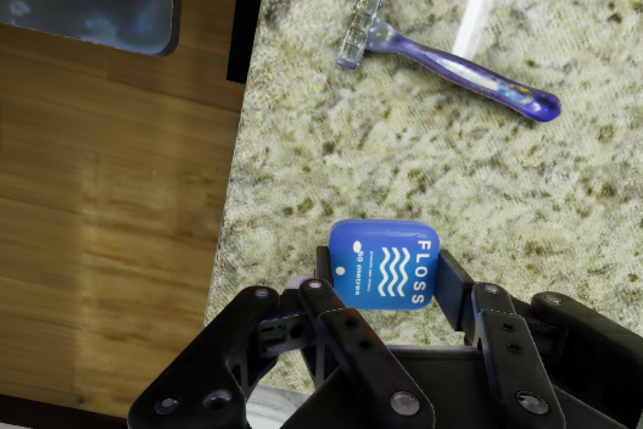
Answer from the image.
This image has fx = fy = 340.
<question>How much more forward travel do the fingers need to be level with the purple-blue razor @ <457, 72> in millimetres? Answer in JSON.</question>
<answer>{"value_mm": 24}</answer>
<question>Align with the purple-blue razor @ <457, 72>: left or right? Answer in JSON.</question>
<answer>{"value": "right"}</answer>
<question>As viewed from the wrist camera, by how much is the purple-blue razor @ <457, 72> above or below the gripper's line in millimetres? Answer in JSON. Use signs: + is down.</question>
<answer>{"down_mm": -92}</answer>
